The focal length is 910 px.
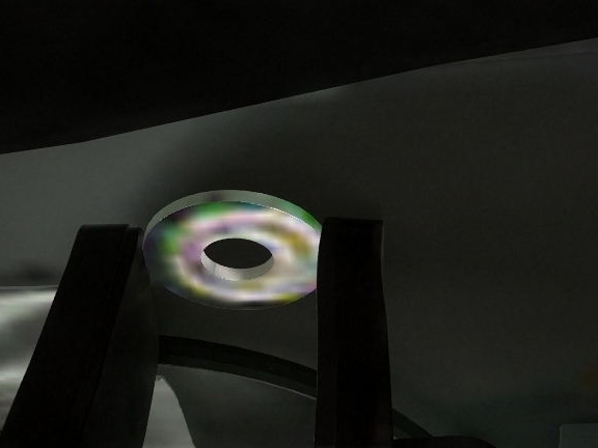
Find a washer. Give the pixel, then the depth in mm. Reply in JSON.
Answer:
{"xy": [201, 217], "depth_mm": 104}

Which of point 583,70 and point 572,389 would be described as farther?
point 572,389

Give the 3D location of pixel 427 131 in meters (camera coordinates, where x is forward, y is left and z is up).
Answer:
(0.100, -0.014, 0.010)

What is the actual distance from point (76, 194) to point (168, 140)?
16mm

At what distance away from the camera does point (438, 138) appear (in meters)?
0.101

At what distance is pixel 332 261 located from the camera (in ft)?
0.331

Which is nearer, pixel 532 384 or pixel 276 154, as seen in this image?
pixel 276 154

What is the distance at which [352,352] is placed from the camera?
0.091m

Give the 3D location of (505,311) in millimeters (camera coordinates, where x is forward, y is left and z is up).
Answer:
(130, -30, -13)

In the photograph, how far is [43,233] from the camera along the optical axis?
117mm

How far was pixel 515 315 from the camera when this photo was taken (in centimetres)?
13.1

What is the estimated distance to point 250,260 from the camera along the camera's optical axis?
0.121 metres

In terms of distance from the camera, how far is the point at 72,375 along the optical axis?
0.090m

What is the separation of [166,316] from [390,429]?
0.191ft

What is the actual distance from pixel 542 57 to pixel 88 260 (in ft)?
0.175

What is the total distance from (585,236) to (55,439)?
6.9 centimetres

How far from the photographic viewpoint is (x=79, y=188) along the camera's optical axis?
4.32 inches

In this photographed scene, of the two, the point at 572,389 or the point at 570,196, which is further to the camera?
the point at 572,389
